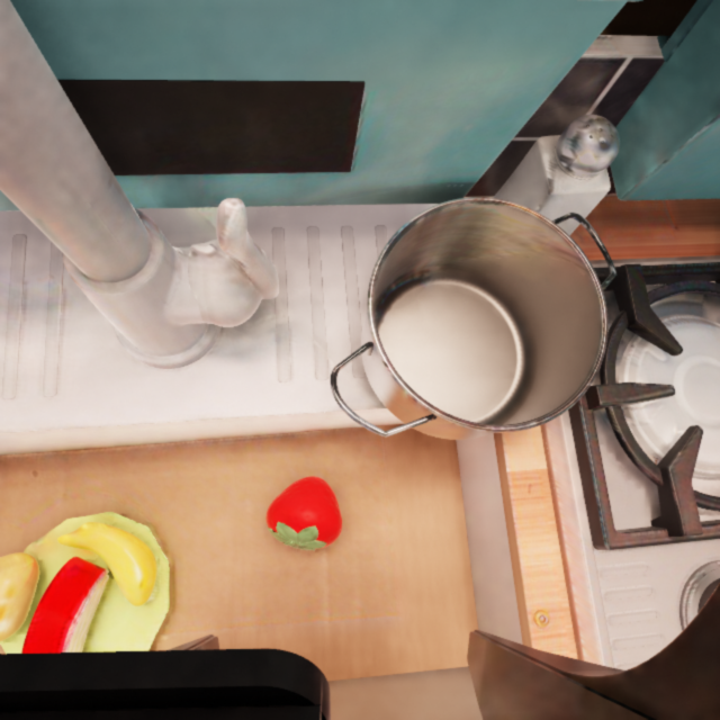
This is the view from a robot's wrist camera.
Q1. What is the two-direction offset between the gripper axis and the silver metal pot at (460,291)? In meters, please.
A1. 0.061 right; 0.073 up

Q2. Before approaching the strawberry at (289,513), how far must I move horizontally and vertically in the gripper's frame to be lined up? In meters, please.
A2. 0.031 left; 0.046 down

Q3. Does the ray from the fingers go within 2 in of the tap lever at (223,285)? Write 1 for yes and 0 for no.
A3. 0

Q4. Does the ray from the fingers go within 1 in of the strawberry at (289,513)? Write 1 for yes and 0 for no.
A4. 0

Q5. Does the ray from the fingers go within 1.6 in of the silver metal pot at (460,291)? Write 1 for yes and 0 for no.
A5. 0

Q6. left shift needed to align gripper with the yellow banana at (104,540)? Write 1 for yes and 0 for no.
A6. 1

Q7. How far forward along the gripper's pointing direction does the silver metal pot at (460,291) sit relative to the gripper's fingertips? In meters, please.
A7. 0.146

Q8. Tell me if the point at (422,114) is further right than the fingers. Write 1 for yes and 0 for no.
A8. 1

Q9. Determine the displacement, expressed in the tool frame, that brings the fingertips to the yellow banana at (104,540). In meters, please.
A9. 0.137 left; 0.064 down; 0.125 forward

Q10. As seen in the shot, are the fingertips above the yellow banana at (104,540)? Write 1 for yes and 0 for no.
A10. 0

